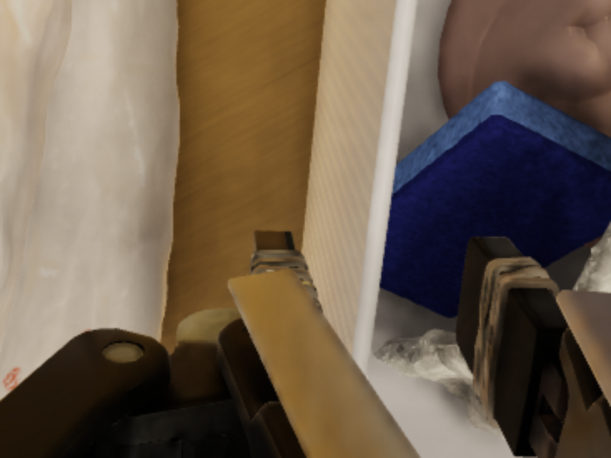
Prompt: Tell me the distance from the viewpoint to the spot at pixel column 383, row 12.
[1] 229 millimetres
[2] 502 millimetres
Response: 1

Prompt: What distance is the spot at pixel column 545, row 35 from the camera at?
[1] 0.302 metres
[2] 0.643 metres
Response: 1

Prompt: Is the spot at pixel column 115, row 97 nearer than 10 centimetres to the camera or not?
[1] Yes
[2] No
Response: 2

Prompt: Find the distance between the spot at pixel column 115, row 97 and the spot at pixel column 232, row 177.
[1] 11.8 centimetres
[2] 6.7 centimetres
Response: 2

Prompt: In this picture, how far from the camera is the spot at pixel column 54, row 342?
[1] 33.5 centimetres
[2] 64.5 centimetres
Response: 1

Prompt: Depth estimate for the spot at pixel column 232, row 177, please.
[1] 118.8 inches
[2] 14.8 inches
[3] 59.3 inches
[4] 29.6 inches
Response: 2

